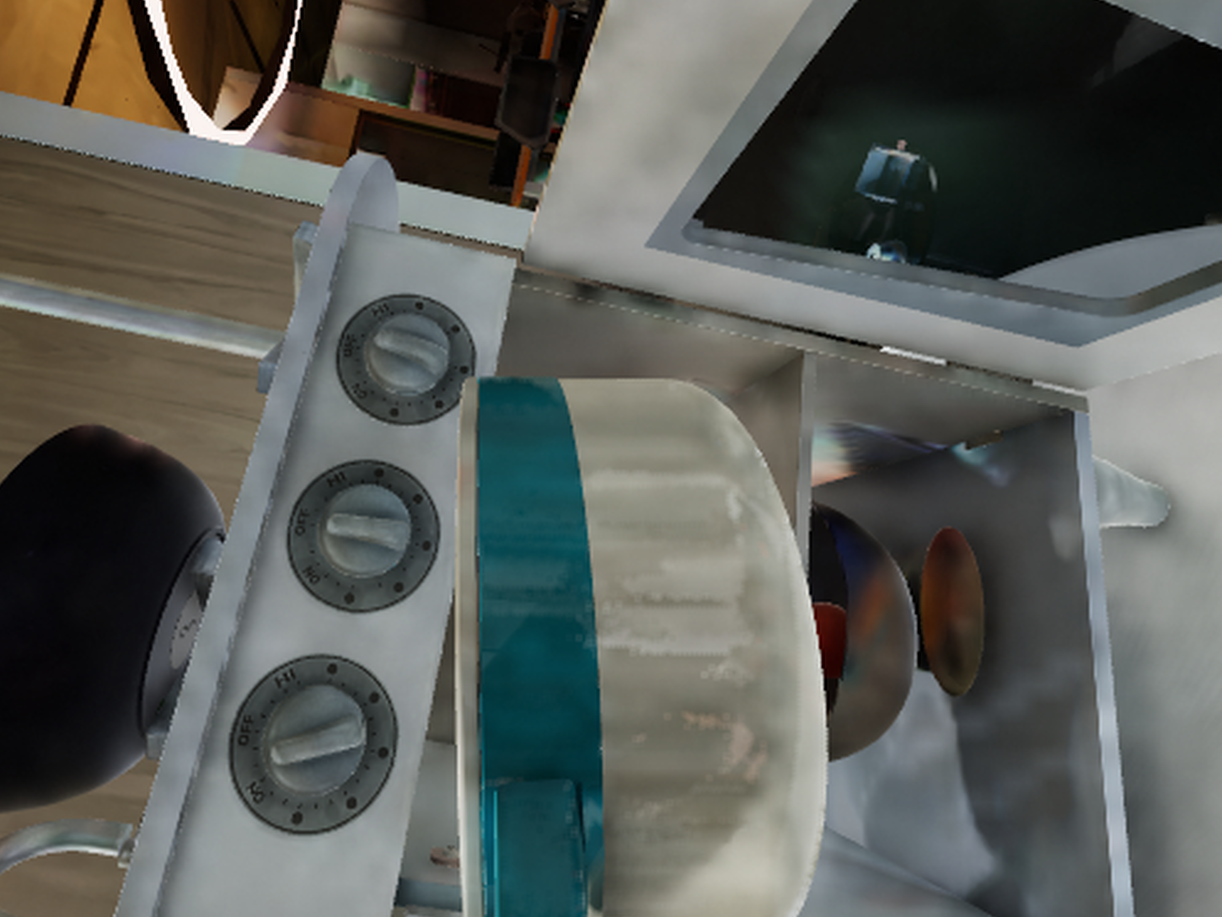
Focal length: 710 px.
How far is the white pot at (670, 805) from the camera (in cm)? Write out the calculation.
True size ≈ 5.7 cm
Opposite edges: (457, 733), (825, 733)
Apparent size = 825 - 457 = 368 px
Depth = focal length · true size / apparent size = 710 · 5.7 / 368 = 11.0 cm
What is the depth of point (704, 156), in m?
0.238
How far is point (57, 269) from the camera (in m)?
1.601
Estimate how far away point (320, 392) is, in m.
0.295
